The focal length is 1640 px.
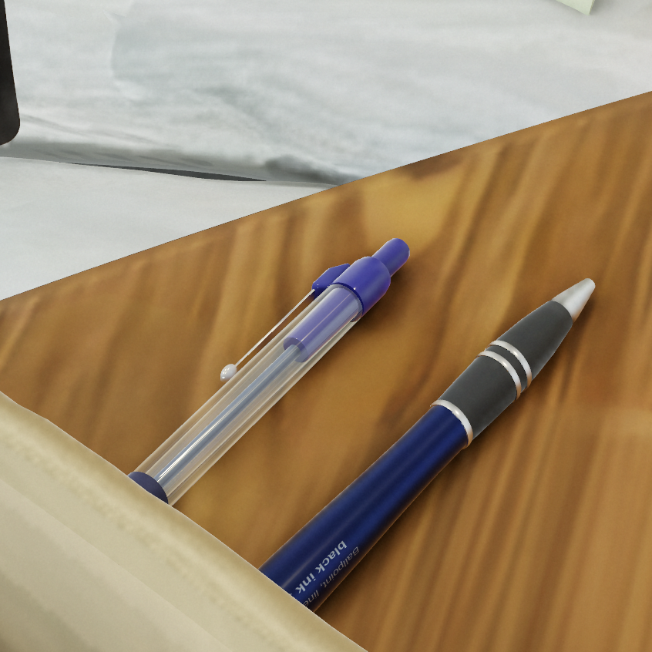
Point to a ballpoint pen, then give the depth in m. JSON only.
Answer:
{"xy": [398, 468], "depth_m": 0.299}

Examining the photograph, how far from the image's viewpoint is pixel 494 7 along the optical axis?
858 millimetres

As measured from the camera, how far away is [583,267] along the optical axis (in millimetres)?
355

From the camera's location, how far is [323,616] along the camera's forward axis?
0.29m

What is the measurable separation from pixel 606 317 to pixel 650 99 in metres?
0.08

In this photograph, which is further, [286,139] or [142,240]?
[286,139]

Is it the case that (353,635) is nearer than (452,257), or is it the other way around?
(353,635)

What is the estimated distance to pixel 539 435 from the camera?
12.53 inches

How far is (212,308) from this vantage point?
0.34 m

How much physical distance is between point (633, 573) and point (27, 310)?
13.6 cm

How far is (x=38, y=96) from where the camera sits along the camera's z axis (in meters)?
0.84

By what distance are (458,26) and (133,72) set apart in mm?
170

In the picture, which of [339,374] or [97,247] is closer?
[339,374]

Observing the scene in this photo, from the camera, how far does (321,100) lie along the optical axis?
0.85 metres

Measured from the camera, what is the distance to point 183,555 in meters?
0.16

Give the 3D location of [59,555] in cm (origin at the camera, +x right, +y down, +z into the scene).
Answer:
(-2.9, 2.5, 17.6)

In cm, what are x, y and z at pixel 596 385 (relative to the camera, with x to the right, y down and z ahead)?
(5.4, 1.2, 32.8)

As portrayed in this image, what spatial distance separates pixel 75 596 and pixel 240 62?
2.229 feet
